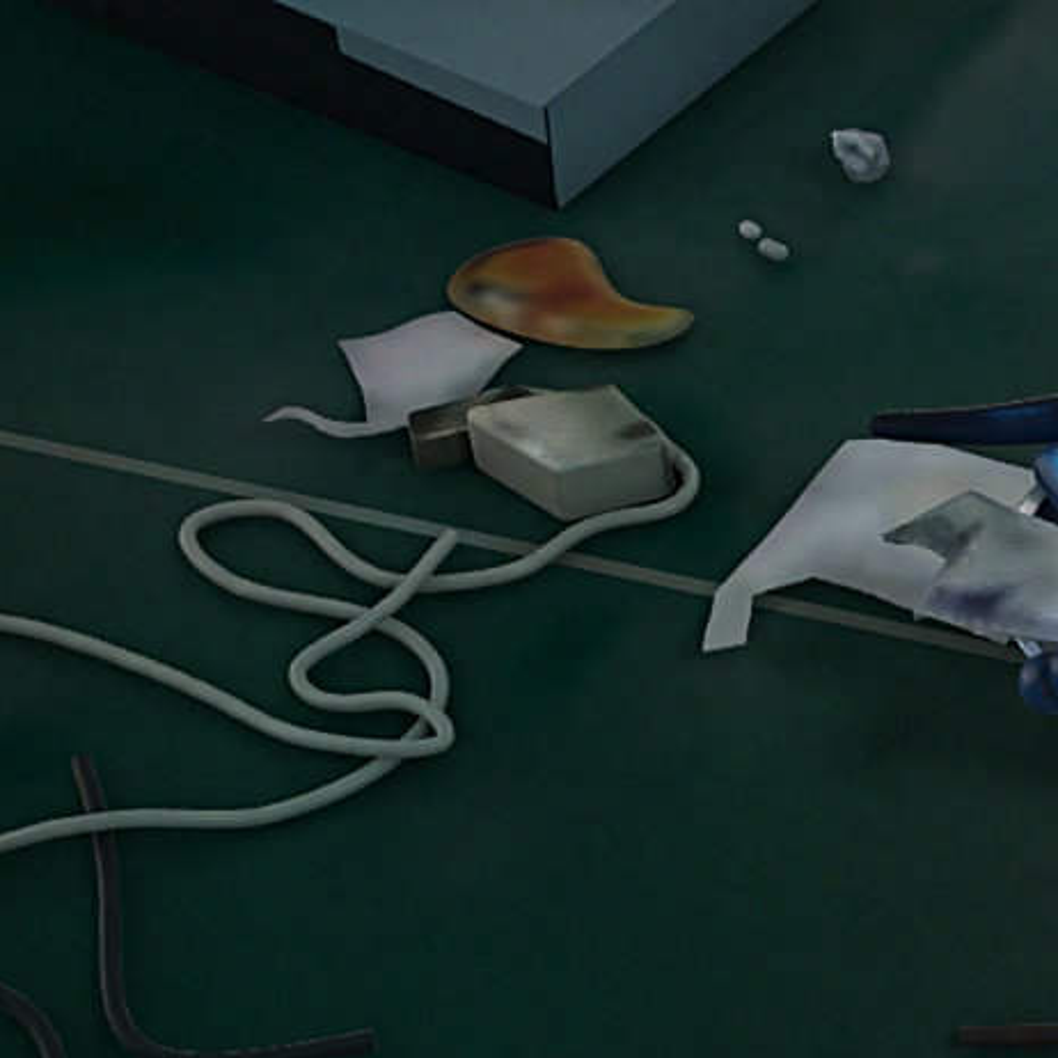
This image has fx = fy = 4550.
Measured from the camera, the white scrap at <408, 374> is 1.5 meters away.
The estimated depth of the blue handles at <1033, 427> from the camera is 1.4 meters.
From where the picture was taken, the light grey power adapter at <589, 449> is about 1.4 meters away.
